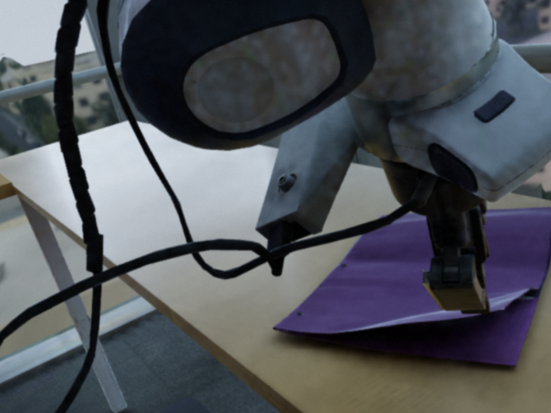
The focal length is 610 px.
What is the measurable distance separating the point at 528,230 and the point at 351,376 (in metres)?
0.274

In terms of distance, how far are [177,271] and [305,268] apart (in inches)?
7.33

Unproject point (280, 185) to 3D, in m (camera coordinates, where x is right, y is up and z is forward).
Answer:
(0.003, 0.012, 0.360)

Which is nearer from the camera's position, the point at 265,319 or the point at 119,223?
the point at 265,319

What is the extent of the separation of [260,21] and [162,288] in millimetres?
589

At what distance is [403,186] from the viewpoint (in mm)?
369

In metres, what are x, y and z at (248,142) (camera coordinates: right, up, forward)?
(-0.012, 0.030, 0.289)

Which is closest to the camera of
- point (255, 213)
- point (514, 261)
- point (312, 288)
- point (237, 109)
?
point (237, 109)

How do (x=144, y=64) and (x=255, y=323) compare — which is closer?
(x=144, y=64)

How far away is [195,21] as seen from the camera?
250 millimetres

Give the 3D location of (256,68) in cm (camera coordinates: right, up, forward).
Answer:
(-0.8, 5.8, 26.1)

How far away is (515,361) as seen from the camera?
48.5 centimetres

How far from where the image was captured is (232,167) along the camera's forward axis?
1267mm

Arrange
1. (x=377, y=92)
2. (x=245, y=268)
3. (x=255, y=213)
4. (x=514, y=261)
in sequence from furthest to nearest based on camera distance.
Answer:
(x=255, y=213), (x=514, y=261), (x=245, y=268), (x=377, y=92)

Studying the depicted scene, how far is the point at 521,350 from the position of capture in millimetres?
505

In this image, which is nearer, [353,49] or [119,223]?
[353,49]

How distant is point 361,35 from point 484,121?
0.077 meters

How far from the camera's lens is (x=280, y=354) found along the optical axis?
0.587 metres

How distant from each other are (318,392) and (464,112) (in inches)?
12.06

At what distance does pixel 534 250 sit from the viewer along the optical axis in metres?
0.627

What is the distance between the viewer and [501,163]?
0.282 m

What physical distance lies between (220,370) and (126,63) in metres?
1.736

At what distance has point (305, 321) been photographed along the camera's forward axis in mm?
615
